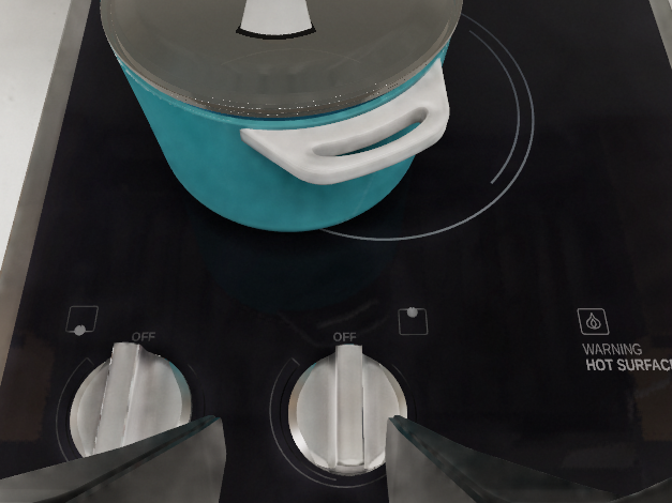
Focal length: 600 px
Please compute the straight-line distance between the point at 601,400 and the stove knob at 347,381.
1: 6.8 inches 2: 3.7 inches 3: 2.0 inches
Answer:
2
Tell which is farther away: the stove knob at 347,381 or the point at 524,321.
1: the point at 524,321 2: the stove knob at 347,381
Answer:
1
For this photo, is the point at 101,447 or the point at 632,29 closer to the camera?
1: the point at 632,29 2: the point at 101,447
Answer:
2
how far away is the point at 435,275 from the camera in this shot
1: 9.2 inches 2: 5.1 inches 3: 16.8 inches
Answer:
1
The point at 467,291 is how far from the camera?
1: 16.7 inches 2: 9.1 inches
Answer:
2
